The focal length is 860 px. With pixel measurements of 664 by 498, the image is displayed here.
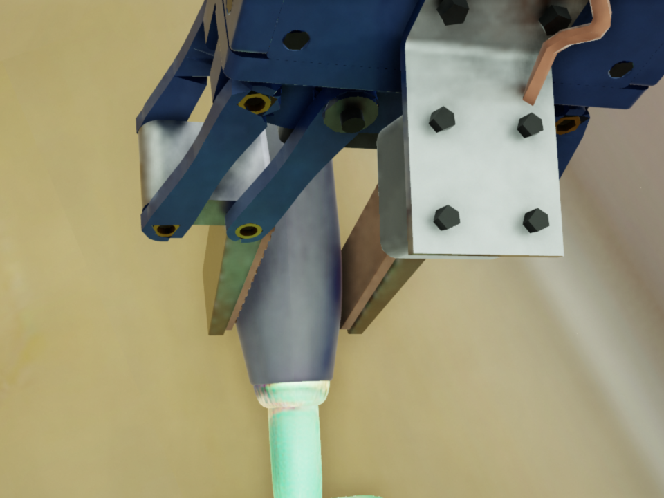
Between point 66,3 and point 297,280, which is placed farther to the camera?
point 66,3

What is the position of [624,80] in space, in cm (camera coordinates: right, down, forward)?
(5.4, -3.1, 16.1)

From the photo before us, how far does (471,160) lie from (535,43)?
2.3 cm

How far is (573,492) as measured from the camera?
0.930 ft

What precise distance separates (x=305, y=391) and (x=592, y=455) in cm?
10.8

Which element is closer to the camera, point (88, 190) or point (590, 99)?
point (590, 99)

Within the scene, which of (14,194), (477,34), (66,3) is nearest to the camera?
(477,34)

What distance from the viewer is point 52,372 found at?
0.936ft

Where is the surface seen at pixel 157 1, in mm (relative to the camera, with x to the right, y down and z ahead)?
(-69, -98, 339)

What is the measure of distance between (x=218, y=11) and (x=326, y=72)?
22 mm

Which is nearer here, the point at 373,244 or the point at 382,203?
the point at 382,203

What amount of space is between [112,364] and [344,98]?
165mm

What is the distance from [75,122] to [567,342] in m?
0.194

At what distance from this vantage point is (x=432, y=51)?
14.2cm

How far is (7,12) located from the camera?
1.091 ft

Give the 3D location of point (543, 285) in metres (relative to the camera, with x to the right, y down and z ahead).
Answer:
(0.074, 0.013, 0.307)

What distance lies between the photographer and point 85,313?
293 millimetres

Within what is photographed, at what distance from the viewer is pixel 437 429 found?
0.288 meters

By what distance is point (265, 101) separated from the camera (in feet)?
0.514

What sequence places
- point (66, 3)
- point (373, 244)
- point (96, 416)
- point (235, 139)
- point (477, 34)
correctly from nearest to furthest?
point (477, 34) → point (235, 139) → point (373, 244) → point (96, 416) → point (66, 3)

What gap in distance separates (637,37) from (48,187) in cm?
22.1

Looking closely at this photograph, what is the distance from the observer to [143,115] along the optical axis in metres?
0.197

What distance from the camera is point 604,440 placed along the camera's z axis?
0.290m
